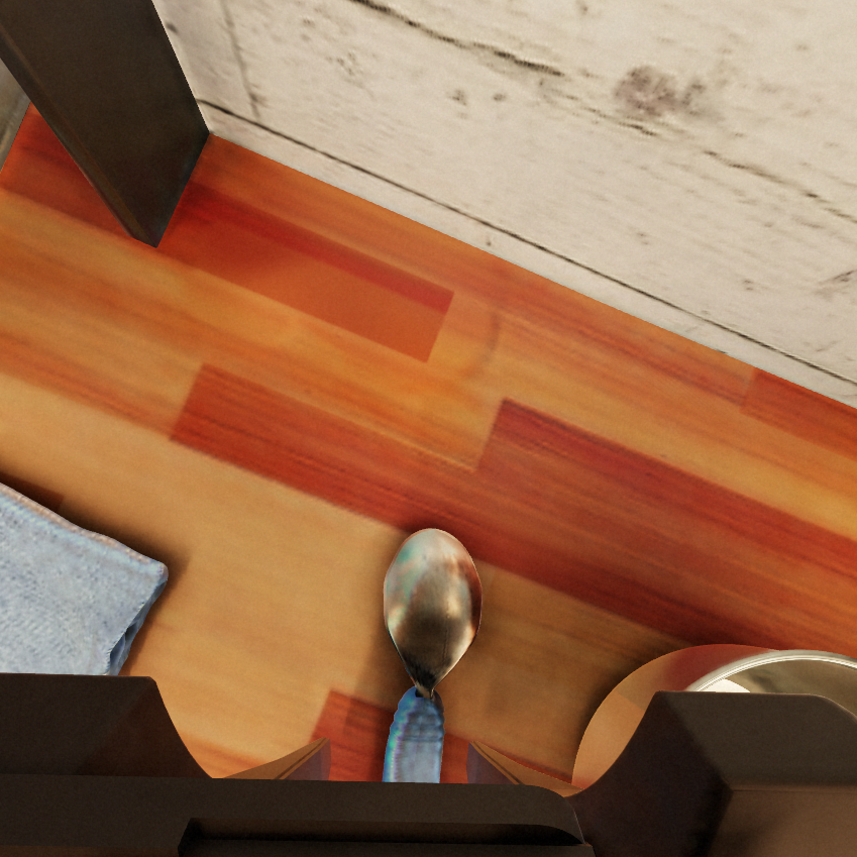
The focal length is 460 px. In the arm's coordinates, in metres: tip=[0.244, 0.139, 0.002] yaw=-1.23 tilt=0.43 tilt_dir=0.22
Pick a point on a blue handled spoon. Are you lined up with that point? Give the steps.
Blue handled spoon: at (421, 583)
Going straight down, the gripper lands at: (398, 743)
Offset right in the picture ≈ 0.006 m
Offset up in the picture ≈ 0.052 m
Picture right, in the arm's axes = (cos(yaw), sin(yaw)) = (cos(-1.23), sin(-1.23)) = (0.334, -0.942)
Picture up, in the arm's axes = (-sin(yaw), cos(yaw)) = (0.942, 0.334)
Move = offset right × picture right + offset up × picture up = 0.006 × (0.334, -0.942) + 0.052 × (0.942, 0.334) = (0.051, 0.012) m
New position = tip + move = (0.244, 0.139) + (0.051, 0.012) = (0.295, 0.151) m
Length of the move = √(0.051² + 0.012²) = 0.052 m
Lined up (within 0.02 m)? 0.052 ≥ 0.02, so no
